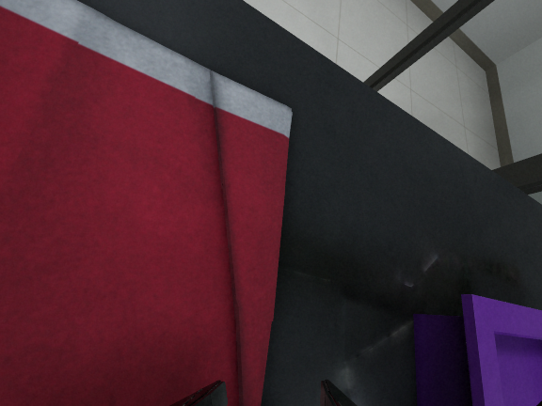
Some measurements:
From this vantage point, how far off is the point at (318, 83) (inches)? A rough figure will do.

10 inches

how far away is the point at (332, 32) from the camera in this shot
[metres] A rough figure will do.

1.52 metres

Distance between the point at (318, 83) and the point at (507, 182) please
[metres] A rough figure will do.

0.35 metres

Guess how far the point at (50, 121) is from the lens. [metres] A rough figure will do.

0.15 metres

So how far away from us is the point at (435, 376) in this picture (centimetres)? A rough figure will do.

20 centimetres

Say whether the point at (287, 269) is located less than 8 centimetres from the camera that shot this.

no

